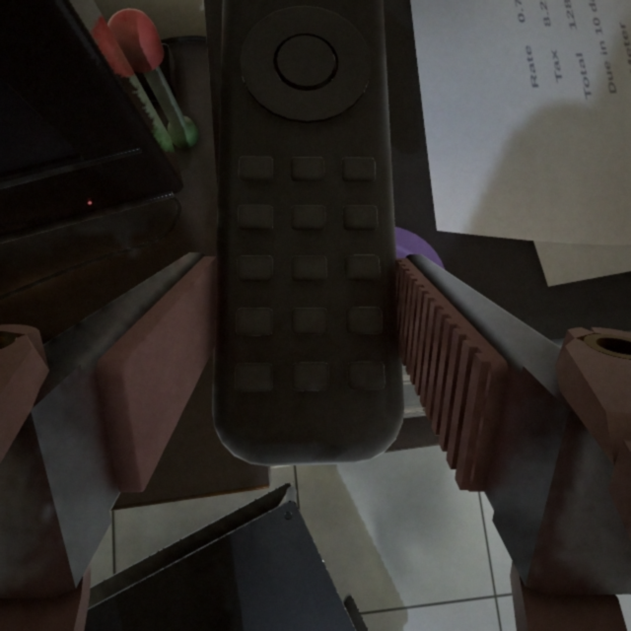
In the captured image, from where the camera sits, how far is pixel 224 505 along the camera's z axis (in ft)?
3.318

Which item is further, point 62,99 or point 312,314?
point 62,99

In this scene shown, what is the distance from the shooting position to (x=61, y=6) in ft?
0.583

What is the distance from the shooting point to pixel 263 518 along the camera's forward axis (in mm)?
709

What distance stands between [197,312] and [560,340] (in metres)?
0.135

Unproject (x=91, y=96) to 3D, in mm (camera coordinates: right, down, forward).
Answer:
(-120, -117, 230)

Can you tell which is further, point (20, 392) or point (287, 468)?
point (287, 468)

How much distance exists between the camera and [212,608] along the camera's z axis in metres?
0.685

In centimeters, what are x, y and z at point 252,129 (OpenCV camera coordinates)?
(-1.5, -4.4, 10.2)

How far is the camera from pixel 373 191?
0.330ft

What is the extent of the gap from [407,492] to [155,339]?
107.9 centimetres

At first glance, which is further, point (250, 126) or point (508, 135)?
point (508, 135)

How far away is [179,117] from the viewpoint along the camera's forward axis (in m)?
0.378

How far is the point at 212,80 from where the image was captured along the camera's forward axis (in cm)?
17.0

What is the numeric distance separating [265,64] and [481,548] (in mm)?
1160

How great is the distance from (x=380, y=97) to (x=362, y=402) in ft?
0.244

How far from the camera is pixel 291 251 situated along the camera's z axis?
97 mm
